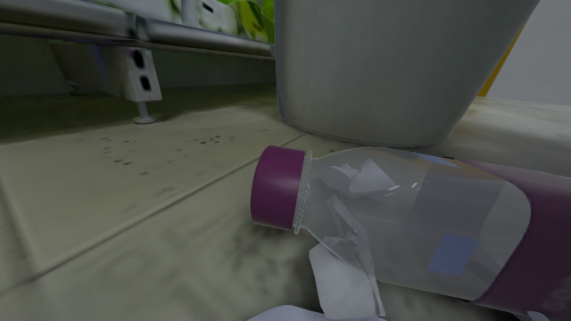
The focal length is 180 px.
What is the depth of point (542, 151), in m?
0.257
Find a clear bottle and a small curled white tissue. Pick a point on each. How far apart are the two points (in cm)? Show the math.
Clear bottle: pixel (375, 199), depth ≈ 5.8 cm
Small curled white tissue: pixel (354, 292), depth ≈ 5.9 cm
Gap across the image ≈ 3.1 cm
Depth gap = 5.9 - 5.8 = 0.1 cm
Total distance = sqrt(gap across the image^2 + depth gap^2) = sqrt(3.1^2 + 0.1^2) = 3.1 cm
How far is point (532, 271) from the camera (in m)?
0.055
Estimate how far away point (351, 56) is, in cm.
18.3
